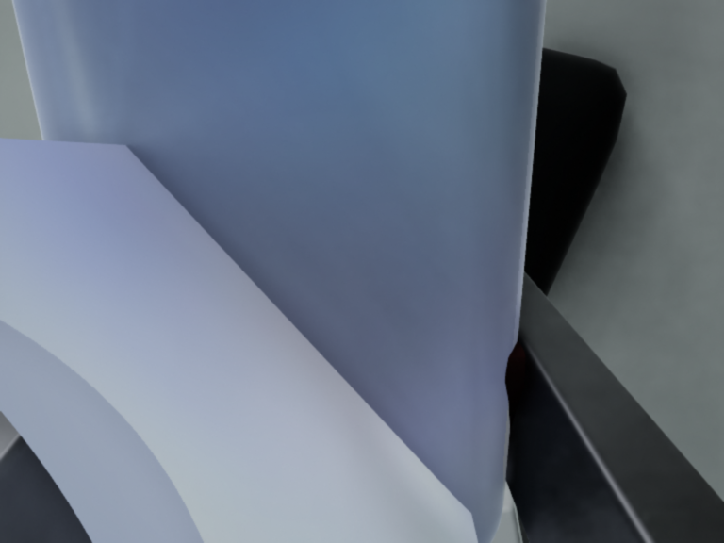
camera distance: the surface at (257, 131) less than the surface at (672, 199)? Yes
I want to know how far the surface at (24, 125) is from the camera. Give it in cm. Around 24.7 centimetres.
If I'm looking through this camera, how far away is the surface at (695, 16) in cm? It's about 13.7 centimetres away.
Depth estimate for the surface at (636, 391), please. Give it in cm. 15.8 centimetres or so.
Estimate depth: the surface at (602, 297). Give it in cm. Estimated at 15.8 centimetres.
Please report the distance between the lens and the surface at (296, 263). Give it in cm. It's 3.3 centimetres away.
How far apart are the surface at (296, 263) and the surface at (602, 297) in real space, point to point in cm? About 16.1 centimetres, straight-line.
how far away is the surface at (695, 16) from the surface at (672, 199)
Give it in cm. 6.2 centimetres or so.
